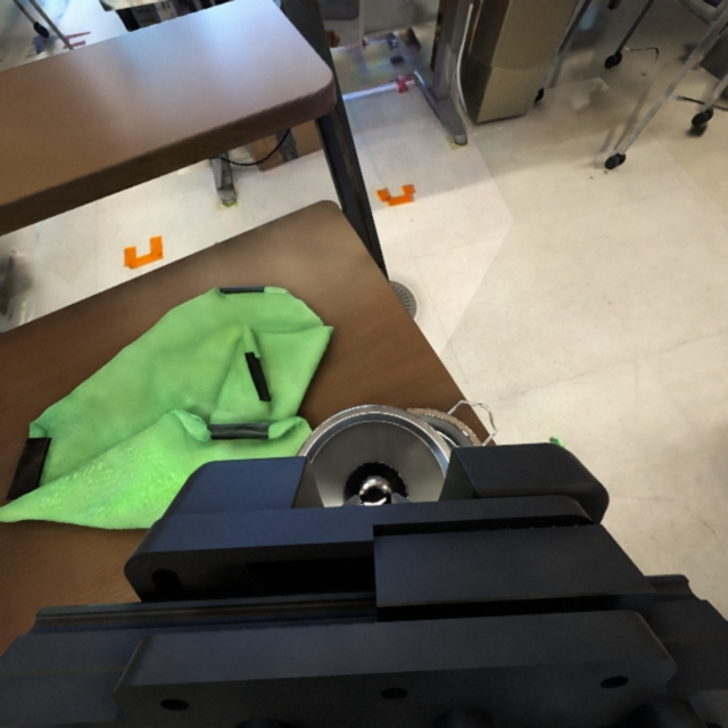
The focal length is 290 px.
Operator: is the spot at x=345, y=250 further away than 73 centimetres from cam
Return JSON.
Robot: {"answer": false}
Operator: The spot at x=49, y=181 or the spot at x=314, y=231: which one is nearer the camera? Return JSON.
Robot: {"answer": "spot at x=49, y=181"}
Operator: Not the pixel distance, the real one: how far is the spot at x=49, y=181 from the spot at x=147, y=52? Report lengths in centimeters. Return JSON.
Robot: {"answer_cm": 14}
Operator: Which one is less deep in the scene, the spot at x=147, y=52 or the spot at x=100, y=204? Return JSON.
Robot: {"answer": "spot at x=147, y=52"}
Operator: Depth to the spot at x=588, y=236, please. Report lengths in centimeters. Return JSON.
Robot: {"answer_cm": 118}
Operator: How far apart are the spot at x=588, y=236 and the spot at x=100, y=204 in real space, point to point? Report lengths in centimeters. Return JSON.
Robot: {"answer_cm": 207}
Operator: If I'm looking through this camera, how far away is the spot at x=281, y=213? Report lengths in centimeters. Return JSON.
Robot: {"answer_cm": 125}
